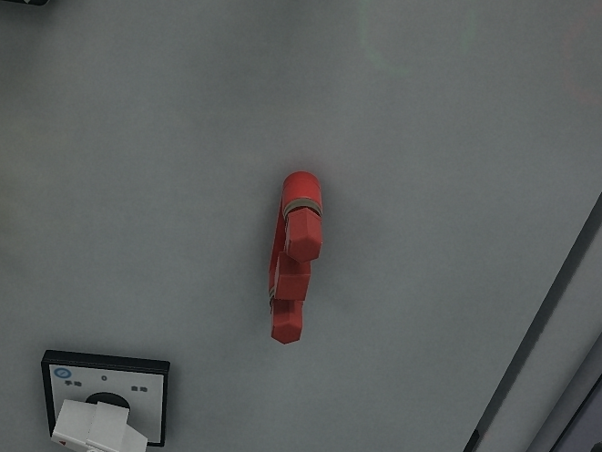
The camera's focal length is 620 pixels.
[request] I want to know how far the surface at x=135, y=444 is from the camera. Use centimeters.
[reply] 24.5 centimeters
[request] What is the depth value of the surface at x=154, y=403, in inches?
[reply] 10.1 inches
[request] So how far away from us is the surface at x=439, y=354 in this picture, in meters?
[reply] 0.252 meters
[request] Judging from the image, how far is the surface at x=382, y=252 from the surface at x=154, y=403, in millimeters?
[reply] 117 millimeters
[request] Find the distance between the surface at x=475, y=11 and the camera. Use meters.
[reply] 0.172 meters
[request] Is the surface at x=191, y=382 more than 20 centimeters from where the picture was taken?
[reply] Yes
